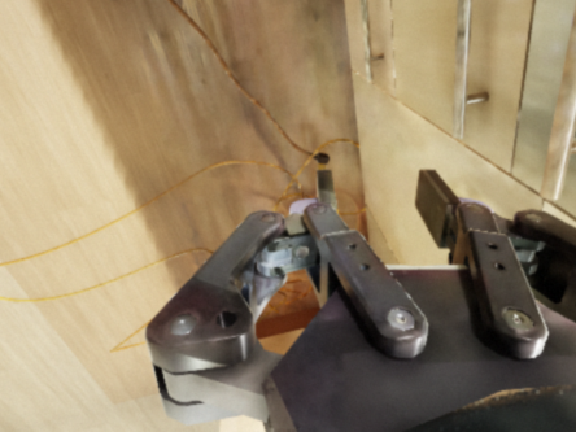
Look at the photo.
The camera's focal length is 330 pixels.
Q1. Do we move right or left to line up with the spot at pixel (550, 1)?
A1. right

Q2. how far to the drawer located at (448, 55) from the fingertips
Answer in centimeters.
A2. 27.7 centimeters

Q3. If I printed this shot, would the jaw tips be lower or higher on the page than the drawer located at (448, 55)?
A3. lower

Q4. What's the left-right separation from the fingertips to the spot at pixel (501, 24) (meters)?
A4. 0.130 meters to the right

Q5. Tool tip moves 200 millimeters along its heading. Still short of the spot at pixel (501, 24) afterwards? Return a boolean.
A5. false

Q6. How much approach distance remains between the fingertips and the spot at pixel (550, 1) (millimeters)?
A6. 105 millimeters

